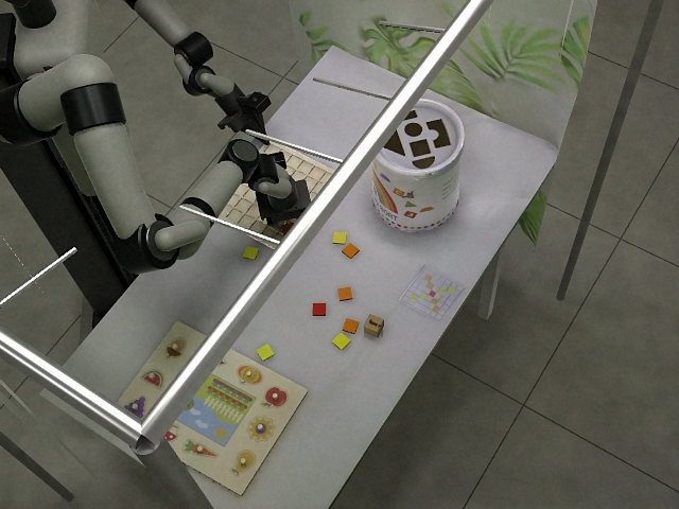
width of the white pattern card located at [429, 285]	0.09 meters
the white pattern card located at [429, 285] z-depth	1.80 meters
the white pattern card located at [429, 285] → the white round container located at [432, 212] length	0.14 meters
